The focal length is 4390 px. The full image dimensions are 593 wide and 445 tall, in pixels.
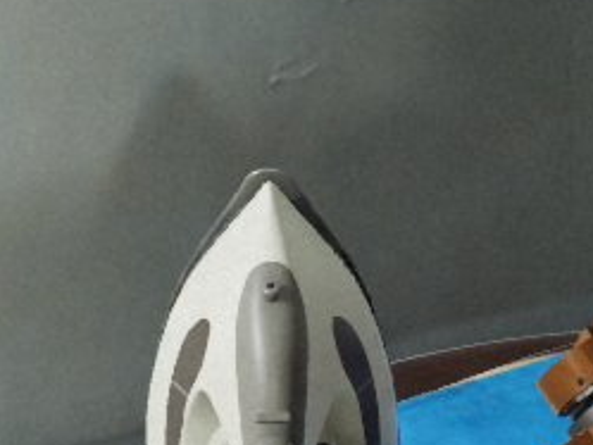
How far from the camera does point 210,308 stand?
6.639ft

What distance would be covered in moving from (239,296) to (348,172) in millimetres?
446

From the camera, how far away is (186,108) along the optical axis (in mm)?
2352

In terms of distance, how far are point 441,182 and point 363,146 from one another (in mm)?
66

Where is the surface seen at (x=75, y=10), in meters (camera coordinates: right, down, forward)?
(-0.115, -0.110, 2.285)

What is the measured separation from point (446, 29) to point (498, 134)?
0.271ft

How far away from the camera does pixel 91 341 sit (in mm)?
2367

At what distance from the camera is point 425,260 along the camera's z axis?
8.185 ft

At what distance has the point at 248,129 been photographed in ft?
7.820

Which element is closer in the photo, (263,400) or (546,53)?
(263,400)

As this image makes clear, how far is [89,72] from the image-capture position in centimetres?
230.5

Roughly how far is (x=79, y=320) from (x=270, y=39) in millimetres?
183

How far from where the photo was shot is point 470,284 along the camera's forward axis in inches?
99.31

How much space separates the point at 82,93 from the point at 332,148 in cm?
17.9

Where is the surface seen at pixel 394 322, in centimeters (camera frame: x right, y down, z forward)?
(5.6, 5.7, 249.7)

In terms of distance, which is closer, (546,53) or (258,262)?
(258,262)

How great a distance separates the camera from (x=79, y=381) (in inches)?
93.38

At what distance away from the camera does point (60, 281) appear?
234.0 cm

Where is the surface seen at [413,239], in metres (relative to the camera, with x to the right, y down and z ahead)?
(0.066, 0.009, 2.484)

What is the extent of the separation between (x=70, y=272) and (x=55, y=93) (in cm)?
10.5
